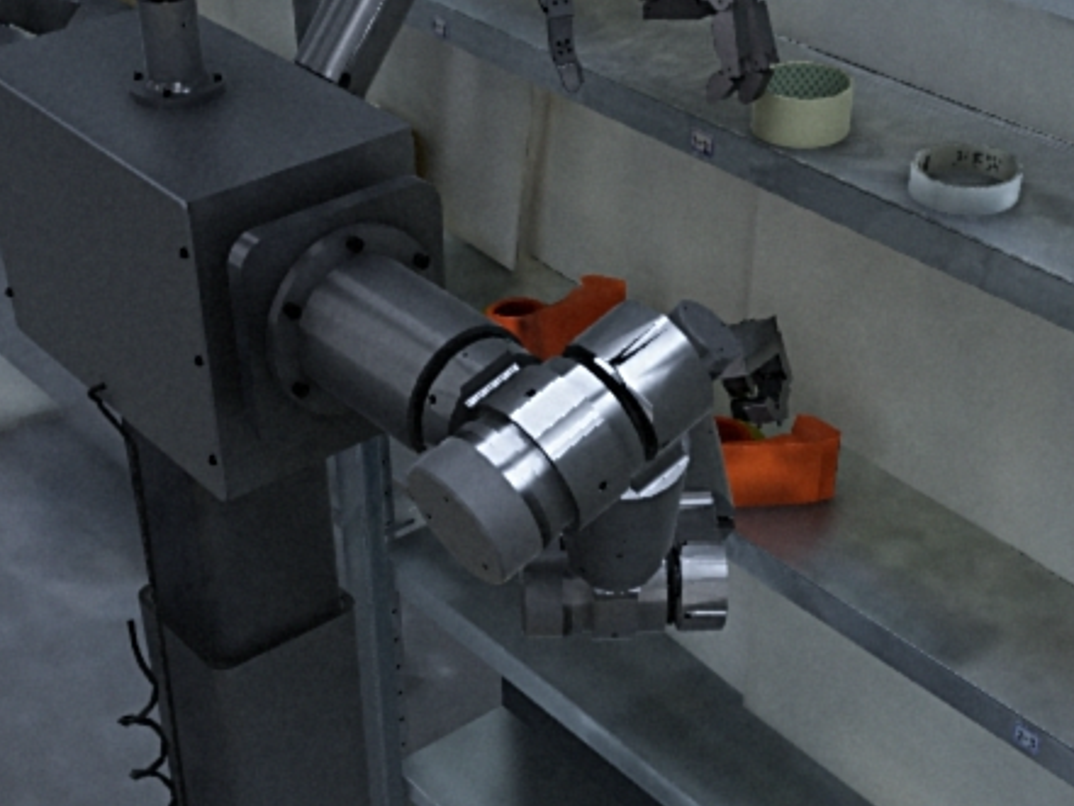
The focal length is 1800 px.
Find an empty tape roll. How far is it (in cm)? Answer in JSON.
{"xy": [926, 164], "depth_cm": 144.1}
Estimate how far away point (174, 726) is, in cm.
151.8
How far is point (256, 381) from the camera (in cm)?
114.7
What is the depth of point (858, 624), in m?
1.65
